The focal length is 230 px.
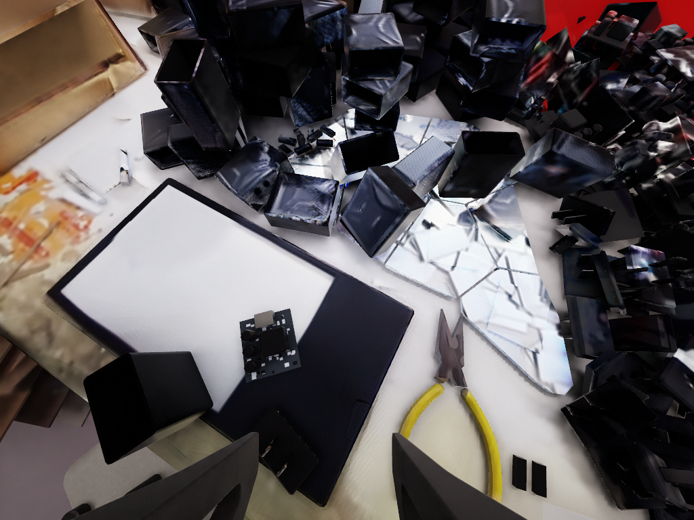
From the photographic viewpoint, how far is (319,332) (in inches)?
6.80

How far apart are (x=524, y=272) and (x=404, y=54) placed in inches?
8.88

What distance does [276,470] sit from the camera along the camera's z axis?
139mm

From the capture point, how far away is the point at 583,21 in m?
0.289

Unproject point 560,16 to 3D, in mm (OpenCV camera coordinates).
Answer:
(246, -281, 270)

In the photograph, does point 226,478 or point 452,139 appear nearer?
point 226,478

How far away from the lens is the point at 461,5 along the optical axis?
232 mm

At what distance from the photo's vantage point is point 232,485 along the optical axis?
2.66 inches

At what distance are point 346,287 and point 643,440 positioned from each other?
0.692 ft

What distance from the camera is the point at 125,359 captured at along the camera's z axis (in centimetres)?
12.2

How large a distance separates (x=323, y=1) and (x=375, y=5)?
0.156 feet

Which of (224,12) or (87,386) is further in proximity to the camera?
(224,12)

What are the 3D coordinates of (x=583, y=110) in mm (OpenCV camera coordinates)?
(218, -139, 217)

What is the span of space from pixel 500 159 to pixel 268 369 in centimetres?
22.1

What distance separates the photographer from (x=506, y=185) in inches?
8.61

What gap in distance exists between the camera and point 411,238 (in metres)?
0.199

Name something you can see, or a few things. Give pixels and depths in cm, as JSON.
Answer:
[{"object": "black adapter shell", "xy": [171, 384], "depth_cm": 13.2}, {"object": "work mat", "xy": [159, 260], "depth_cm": 19.2}, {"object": "circuit board", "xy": [277, 344], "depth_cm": 15.7}, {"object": "shiny flat sheet", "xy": [514, 312], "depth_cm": 17.5}]

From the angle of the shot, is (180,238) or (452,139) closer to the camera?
(180,238)
